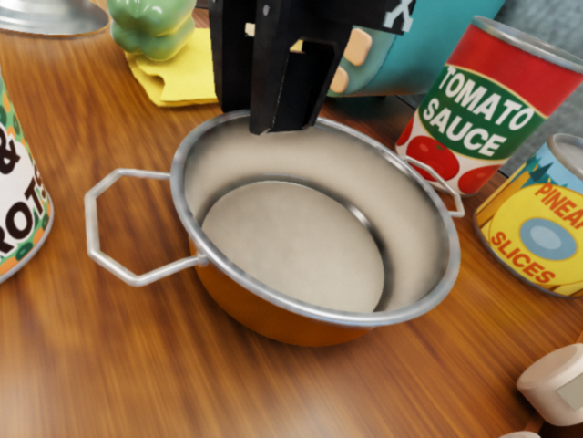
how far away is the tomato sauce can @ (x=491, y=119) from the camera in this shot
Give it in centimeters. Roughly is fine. Around 16 centimetres.
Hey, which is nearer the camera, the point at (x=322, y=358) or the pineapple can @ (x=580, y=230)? The point at (x=322, y=358).
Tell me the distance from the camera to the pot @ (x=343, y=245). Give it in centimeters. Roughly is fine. Around 13 centimetres.
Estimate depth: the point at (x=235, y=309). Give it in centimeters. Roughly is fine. Around 9 centimetres.
